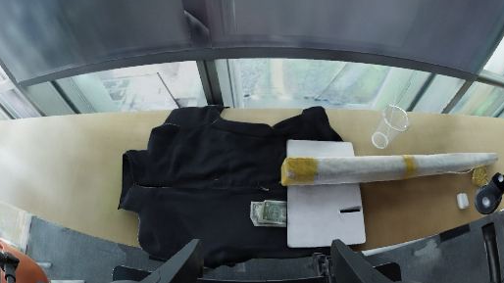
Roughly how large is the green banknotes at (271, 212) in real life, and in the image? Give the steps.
Real size ≈ 8.5 cm
Edges: (251, 212), (286, 213)
Apparent size = √((286 - 251)² + (213 - 212)²) = 35 px
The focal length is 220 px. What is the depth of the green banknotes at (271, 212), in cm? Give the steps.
Depth = focal length × real size / apparent size = 220 × 8.5 / 35 = 53.4 cm
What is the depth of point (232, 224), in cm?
50.8
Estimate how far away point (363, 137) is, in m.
0.68
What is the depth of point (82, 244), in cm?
100.9
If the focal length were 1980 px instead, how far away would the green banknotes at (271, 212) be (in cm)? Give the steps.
Depth = focal length × real size / apparent size = 1980 × 8.5 / 35 = 480.9 cm
